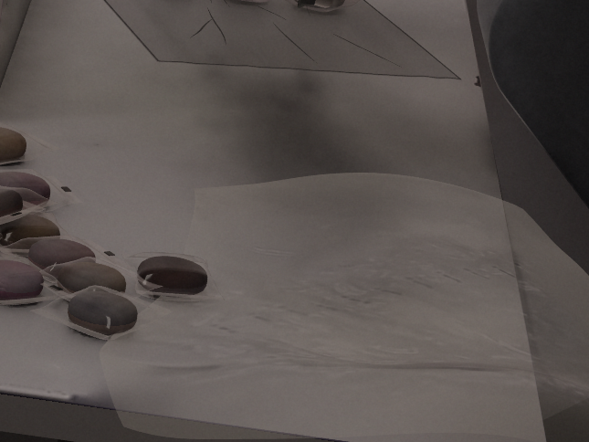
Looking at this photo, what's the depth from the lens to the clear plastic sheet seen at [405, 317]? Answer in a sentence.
The estimated depth of the clear plastic sheet seen at [405, 317] from the camera is 2.10 m.
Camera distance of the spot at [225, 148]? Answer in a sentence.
Measured from the camera, the spot at [225, 148] is 2.46 m away.
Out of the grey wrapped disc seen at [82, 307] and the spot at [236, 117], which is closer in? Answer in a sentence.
In this photo, of the grey wrapped disc seen at [82, 307] and the spot at [236, 117], the one closer to the camera is the grey wrapped disc seen at [82, 307].
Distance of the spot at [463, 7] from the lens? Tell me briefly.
The spot at [463, 7] sits 2.99 m from the camera.
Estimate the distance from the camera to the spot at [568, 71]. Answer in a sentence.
Along the camera's viewing axis, the spot at [568, 71] is 2.44 m out.
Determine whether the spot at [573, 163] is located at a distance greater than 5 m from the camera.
no
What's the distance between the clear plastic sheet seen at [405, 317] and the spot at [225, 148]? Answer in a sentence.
A straight line from the clear plastic sheet seen at [405, 317] to the spot at [225, 148] would be 0.39 m long.
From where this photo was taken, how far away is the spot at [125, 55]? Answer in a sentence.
The photo places the spot at [125, 55] at a depth of 2.66 m.
